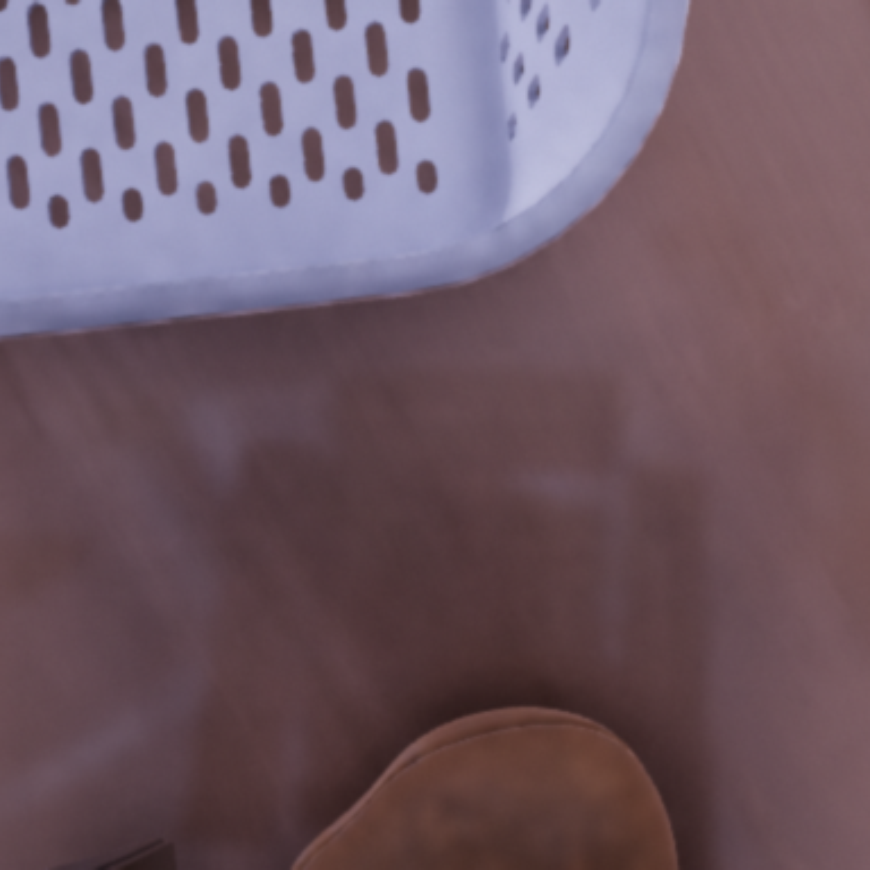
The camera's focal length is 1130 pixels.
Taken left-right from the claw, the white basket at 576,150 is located 15mm to the right.
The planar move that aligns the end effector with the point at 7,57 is 67mm to the left and 97mm up.
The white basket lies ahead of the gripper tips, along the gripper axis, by 8mm.
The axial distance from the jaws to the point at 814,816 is 20mm.
